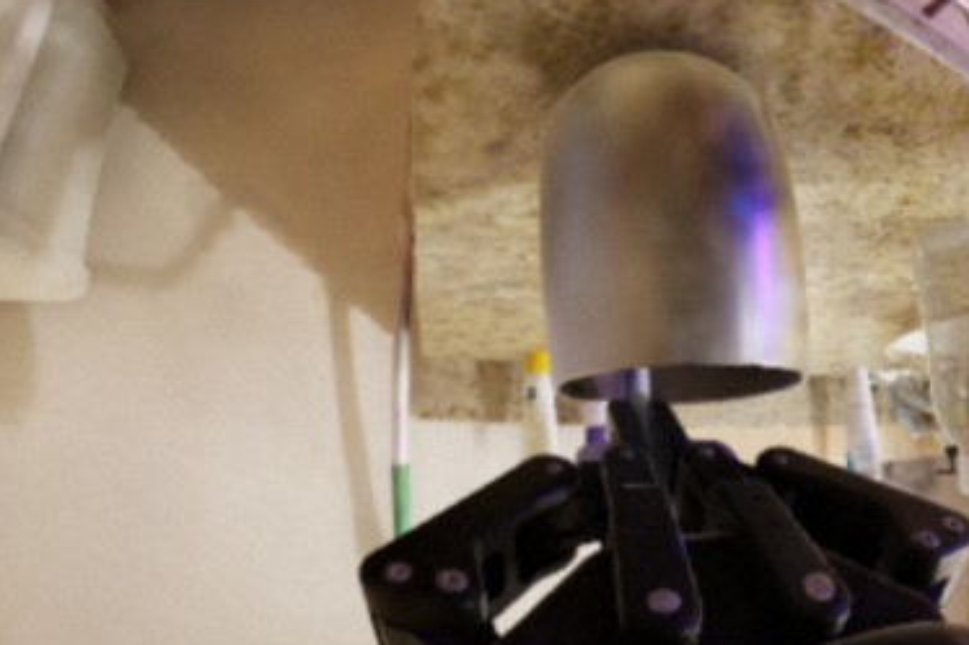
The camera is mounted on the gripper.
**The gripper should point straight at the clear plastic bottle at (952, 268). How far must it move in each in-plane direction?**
8.1 in to the right and 2.0 in up

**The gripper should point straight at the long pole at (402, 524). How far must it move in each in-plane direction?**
7.3 in to the left and 10.3 in down

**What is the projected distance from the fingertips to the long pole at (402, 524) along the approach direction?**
Around 11.9 in

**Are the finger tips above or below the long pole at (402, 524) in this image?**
Above

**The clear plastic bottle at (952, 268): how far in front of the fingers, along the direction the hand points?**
Around 3.2 in

